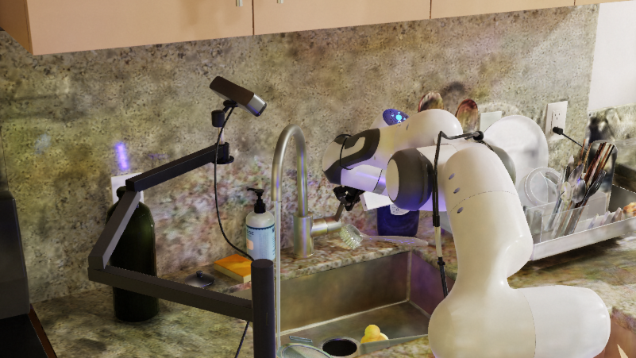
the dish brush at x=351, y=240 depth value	2.13 metres
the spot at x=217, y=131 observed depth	1.97 metres
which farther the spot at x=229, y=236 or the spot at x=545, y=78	the spot at x=545, y=78
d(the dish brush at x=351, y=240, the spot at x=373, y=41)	0.49 metres
